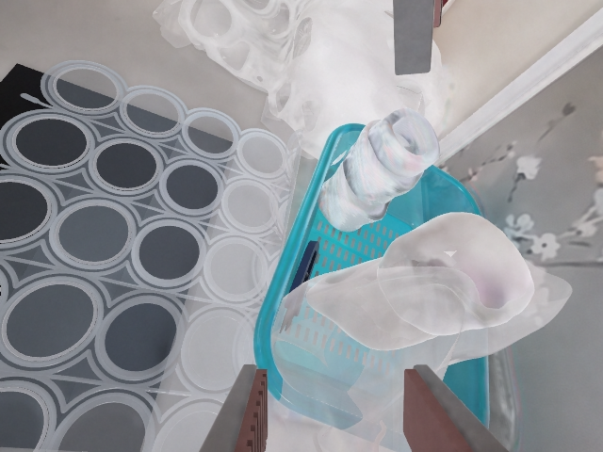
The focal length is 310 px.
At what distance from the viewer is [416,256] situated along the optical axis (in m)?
0.21

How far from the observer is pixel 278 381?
207 mm

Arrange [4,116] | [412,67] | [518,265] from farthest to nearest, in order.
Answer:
1. [4,116]
2. [518,265]
3. [412,67]

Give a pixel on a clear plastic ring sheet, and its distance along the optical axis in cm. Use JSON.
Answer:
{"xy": [223, 234], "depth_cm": 31.2}

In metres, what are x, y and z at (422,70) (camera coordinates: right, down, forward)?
(0.074, -0.095, 0.189)

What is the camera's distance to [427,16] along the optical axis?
0.548ft

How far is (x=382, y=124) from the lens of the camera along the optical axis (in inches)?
10.78

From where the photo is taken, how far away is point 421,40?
0.579ft

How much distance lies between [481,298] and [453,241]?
0.04 metres

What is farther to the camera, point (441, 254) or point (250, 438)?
point (441, 254)

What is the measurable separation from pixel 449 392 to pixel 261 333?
0.16 meters

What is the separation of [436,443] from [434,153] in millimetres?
260

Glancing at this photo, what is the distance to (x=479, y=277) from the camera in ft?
0.65

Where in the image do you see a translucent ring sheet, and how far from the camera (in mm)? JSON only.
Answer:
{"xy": [95, 96], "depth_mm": 318}

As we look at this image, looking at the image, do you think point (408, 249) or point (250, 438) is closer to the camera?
point (250, 438)

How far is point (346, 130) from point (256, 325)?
9.01 inches

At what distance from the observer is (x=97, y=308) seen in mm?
245

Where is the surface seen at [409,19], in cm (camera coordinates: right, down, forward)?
(5.9, -11.4, 17.1)

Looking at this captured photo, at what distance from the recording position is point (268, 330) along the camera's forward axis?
0.22 metres
